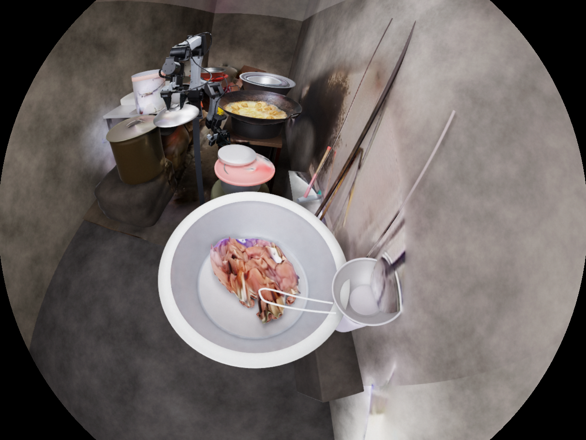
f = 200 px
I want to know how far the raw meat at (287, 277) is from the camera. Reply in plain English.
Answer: Roughly 89.1 centimetres from the viewpoint.
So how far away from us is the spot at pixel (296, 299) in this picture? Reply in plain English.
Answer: That's 86.0 centimetres.
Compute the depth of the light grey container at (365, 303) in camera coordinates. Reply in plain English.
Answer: Close to 70.5 centimetres.
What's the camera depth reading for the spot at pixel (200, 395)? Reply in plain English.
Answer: 78.5 centimetres.
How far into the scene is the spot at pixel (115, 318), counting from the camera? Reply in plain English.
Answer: About 89.3 centimetres from the camera.
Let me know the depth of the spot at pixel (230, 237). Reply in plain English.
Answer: Close to 98.1 centimetres.
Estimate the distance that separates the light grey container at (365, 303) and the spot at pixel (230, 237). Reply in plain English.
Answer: Just about 69.2 centimetres.
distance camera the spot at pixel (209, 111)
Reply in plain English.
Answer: 110.3 centimetres or so.
